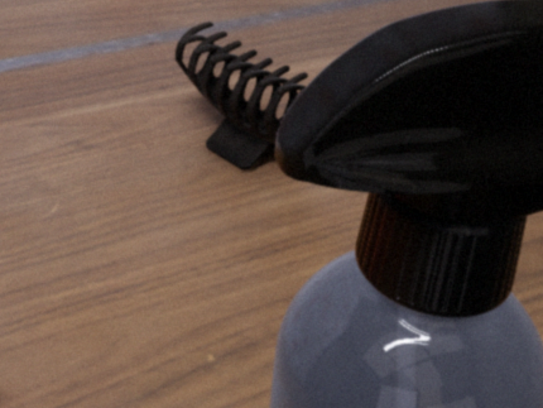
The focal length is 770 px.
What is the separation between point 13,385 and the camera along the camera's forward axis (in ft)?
0.940

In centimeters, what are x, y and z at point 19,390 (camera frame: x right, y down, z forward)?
(-9.4, 6.9, 28.5)

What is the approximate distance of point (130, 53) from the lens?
515 mm

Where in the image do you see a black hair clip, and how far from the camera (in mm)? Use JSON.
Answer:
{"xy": [251, 124], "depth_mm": 405}

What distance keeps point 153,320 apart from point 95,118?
16.7 cm

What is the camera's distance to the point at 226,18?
574 mm

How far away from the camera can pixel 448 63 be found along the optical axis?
13.3 centimetres

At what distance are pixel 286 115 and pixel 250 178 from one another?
0.859 ft

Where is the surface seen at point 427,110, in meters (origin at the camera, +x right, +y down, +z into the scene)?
(0.027, -0.017, 0.137)

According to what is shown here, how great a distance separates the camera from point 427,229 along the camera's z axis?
0.492 ft

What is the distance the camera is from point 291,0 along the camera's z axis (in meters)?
0.610

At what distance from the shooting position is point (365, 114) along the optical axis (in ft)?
0.442

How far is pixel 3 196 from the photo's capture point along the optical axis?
37.7 centimetres
